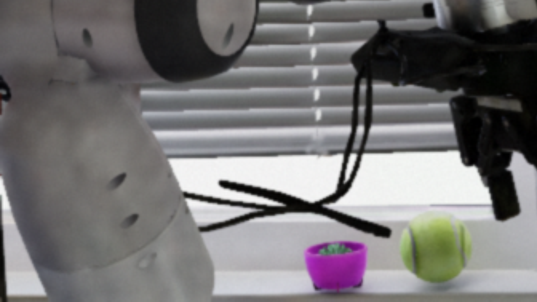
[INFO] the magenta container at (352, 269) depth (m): 3.26
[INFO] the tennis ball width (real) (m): 0.06
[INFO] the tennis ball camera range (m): 3.25
